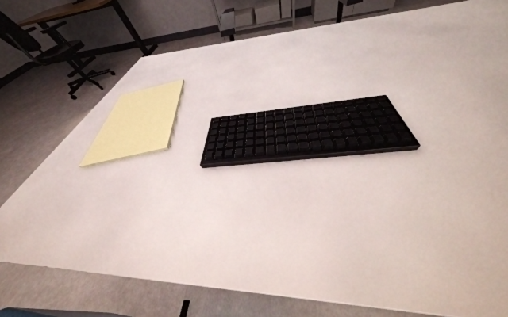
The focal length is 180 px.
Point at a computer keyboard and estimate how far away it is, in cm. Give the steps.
Pixel: (295, 127)
Edge pixels: (206, 139), (404, 122)
Size in the image = √((404 - 206)² + (139 - 122)²) = 199 px
Real size ≈ 34.9 cm
Depth = focal length × real size / size in the image = 180 × 34.9 / 199 = 31.6 cm
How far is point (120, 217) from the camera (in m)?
0.31
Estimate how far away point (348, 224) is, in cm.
23.7
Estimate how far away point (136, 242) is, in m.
0.28
